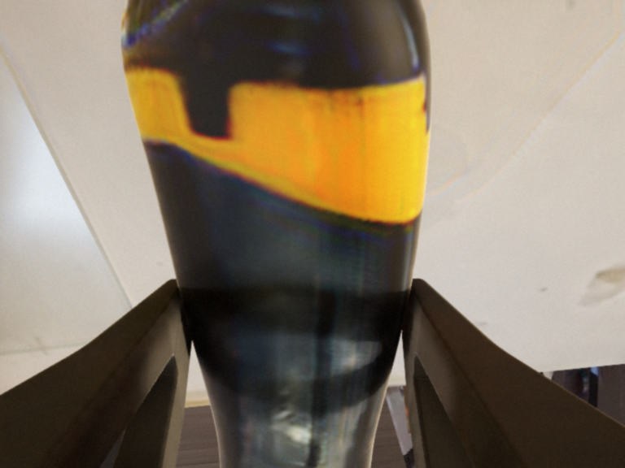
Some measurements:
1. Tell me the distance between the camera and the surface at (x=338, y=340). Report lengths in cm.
11.4
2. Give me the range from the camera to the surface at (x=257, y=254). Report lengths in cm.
10.3
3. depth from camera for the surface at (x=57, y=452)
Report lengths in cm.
6.7
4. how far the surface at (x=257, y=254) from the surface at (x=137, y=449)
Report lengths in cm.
3.8
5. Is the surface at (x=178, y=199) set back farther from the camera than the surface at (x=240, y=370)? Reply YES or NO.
NO
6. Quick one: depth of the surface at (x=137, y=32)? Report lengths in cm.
8.5
